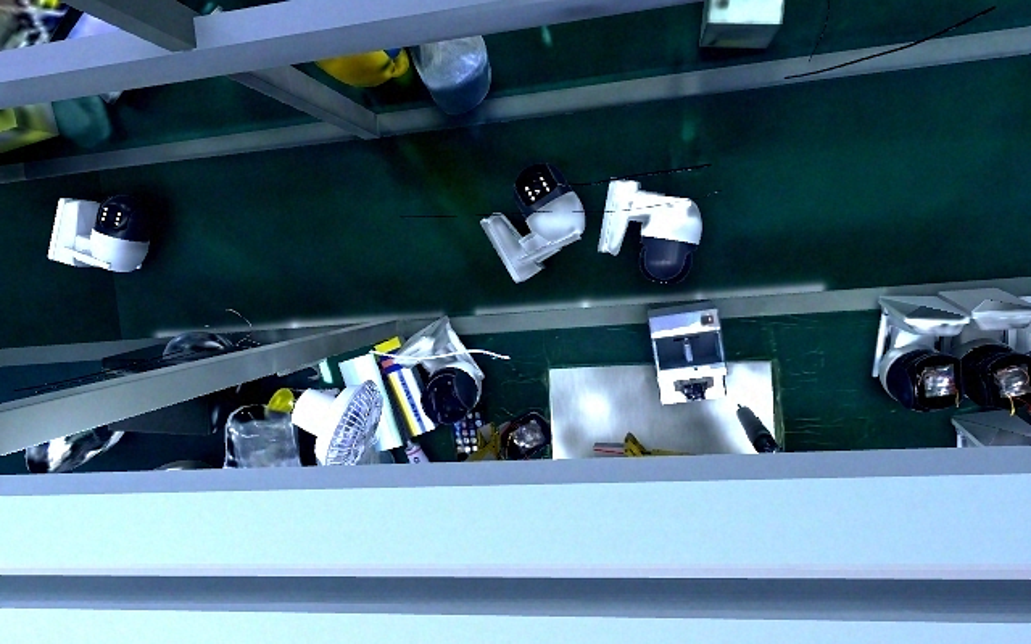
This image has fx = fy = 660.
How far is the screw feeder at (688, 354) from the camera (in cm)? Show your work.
Real span ≈ 19.0 cm
Edge pixels: (682, 305), (695, 400)
Span in pixels = √((695 − 682)² + (400 − 305)²) = 96 px
Distance from the camera = focal length × real span / span in pixels = 660 × 19.0 / 96 = 130.6 cm
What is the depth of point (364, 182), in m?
1.454
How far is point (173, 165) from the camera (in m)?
1.531
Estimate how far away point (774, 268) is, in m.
1.322
